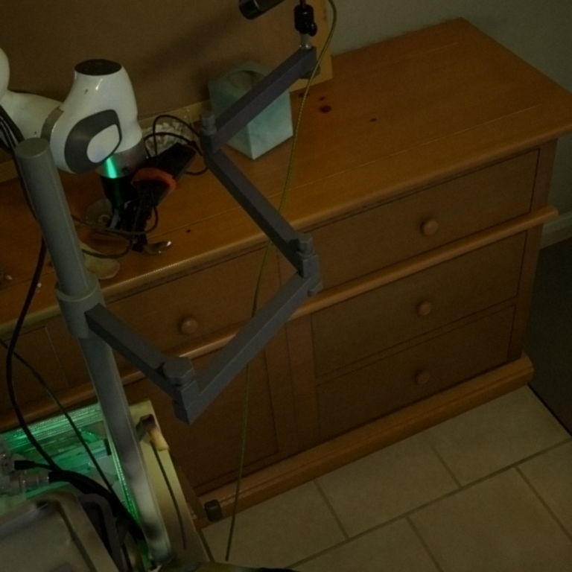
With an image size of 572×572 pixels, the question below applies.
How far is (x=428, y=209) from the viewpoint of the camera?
182.6cm

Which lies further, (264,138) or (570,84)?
(570,84)

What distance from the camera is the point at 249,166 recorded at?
1729mm

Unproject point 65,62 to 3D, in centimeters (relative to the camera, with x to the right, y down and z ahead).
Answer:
(-41.6, -42.1, 166.0)

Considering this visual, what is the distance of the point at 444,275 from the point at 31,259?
90.9 centimetres

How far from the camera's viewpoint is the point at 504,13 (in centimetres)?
216.8

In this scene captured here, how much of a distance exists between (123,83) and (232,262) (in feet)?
1.55

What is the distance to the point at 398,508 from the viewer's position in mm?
2149

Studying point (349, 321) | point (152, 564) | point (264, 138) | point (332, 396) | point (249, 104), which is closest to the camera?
point (249, 104)

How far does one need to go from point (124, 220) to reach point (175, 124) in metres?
0.36

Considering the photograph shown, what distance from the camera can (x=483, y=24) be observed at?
2.16 meters

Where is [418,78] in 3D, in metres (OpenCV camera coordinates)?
(0.289, -0.450, 1.914)

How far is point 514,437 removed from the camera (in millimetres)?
2270

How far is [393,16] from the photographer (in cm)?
203.1

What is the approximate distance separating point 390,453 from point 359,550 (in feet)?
0.92

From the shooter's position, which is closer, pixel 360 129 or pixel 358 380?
pixel 360 129

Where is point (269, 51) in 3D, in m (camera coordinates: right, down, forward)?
(-0.033, -0.485, 1.820)

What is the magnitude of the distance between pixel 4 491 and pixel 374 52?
4.141 feet

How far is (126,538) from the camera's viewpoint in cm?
131.4

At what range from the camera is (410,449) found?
2266mm

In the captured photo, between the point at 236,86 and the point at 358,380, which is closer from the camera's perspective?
the point at 236,86

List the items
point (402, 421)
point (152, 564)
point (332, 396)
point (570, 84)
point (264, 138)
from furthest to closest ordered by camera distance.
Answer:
point (570, 84)
point (402, 421)
point (332, 396)
point (264, 138)
point (152, 564)

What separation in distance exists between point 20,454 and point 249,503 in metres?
0.86
